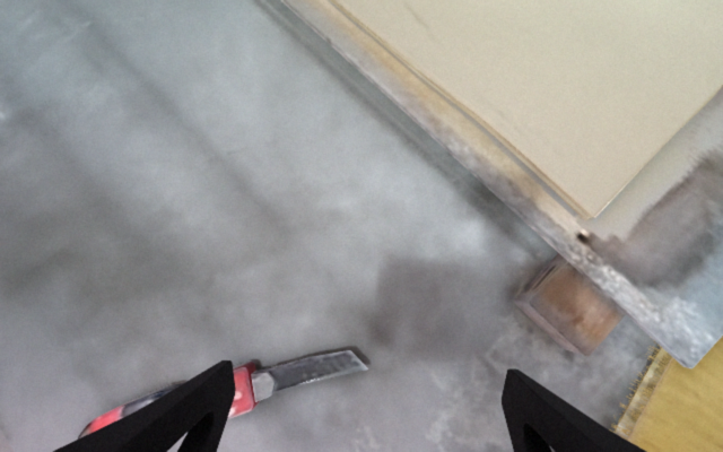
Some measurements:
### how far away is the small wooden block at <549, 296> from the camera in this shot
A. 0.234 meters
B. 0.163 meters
A.

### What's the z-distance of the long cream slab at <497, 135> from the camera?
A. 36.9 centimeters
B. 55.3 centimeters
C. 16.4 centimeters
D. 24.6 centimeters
D.

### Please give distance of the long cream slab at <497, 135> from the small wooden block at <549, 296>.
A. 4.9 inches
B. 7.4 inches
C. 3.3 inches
A.

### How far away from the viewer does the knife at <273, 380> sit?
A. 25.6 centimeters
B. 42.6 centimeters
A.

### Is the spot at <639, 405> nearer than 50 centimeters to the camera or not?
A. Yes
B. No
A.

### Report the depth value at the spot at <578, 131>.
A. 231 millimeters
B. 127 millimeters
A.

